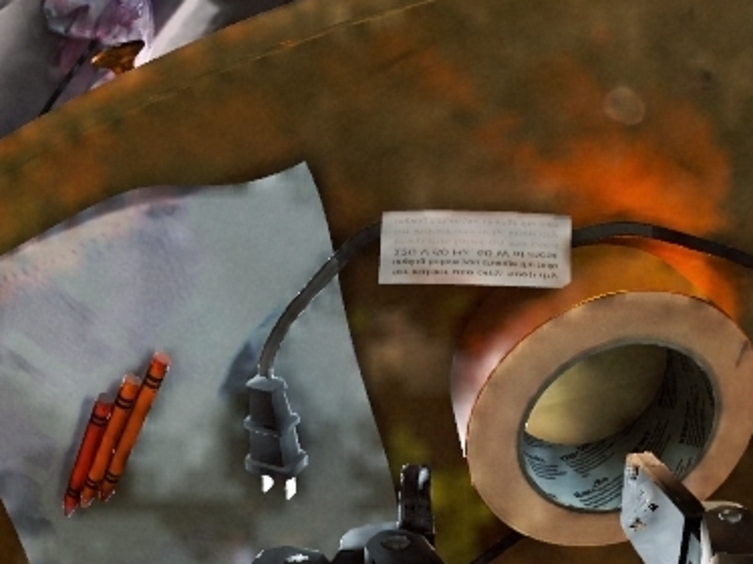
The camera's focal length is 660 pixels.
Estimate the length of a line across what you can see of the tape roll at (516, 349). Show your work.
Real size ~ 11.1 cm
Opposite edges: (467, 464), (736, 322)
Size in the image = sqrt((736 - 467)**2 + (464 - 322)**2) = 304 px
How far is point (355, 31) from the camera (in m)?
0.21
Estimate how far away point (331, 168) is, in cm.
23.2
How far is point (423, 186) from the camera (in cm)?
23.8
